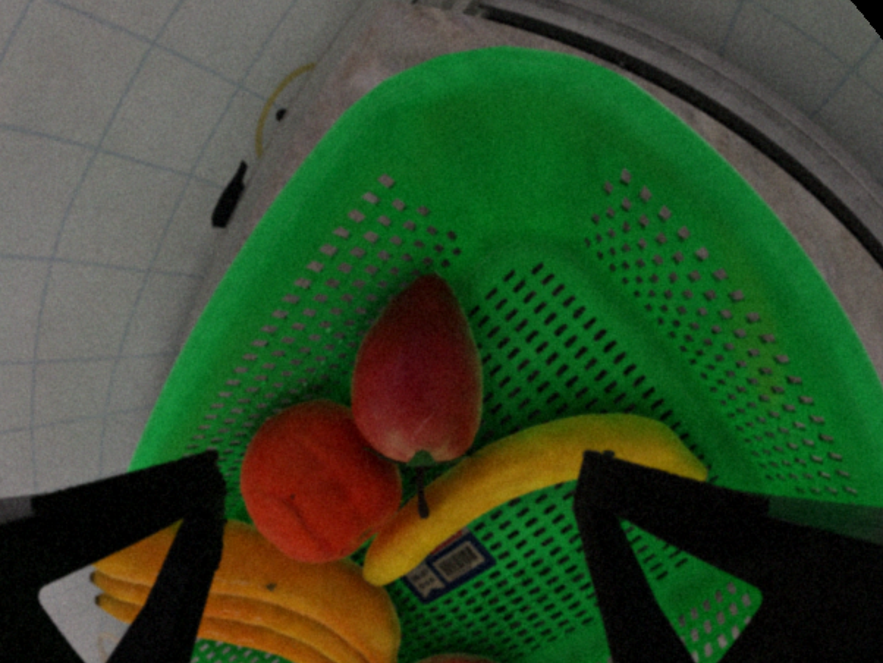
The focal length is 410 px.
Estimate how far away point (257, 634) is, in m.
0.221
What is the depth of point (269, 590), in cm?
19.0
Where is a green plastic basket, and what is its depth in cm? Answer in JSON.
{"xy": [528, 138], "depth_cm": 10.2}
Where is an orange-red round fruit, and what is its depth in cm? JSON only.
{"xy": [323, 462], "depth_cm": 15.8}
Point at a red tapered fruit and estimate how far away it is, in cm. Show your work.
Location: (404, 371)
Opposite edges: (350, 396), (482, 396)
Size in pixels = 482 - 350 = 132 px
Actual size ≈ 5.1 cm
Distance from the camera = focal length · actual size / size in pixels = 410 · 5.1 / 132 = 15.8 cm
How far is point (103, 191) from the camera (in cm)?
17.8
